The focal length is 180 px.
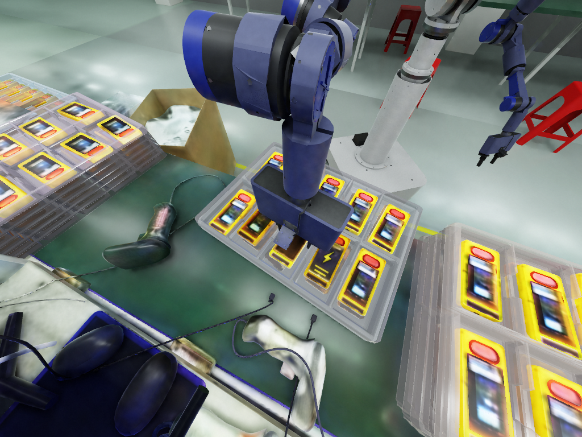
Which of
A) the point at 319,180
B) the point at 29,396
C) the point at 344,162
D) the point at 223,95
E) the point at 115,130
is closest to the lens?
the point at 223,95

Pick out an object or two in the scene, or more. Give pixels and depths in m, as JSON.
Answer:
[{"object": "black mouse", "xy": [94, 348], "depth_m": 0.277}, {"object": "dark lightning-bolt label", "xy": [325, 264], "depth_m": 0.382}, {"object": "white barcode scanner", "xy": [266, 337], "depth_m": 0.315}]

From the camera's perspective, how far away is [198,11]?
11.7 centimetres

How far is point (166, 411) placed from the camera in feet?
0.877

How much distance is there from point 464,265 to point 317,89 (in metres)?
0.397

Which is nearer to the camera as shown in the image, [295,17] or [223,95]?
[223,95]

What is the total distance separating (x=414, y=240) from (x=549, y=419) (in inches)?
11.85

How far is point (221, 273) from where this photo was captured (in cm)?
40.7

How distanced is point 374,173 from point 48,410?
145.5 centimetres

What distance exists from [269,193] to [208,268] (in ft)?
0.909

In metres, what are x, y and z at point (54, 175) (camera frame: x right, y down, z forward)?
(-0.553, -0.100, 0.411)

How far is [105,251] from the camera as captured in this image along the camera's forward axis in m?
0.353

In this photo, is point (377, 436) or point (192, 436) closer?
point (192, 436)

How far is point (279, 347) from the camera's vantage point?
0.300m

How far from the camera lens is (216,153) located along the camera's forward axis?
1.298m

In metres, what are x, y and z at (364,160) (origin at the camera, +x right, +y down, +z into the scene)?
(0.519, -0.407, 1.239)

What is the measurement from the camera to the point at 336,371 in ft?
1.062

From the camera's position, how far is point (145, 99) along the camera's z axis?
3.684 feet
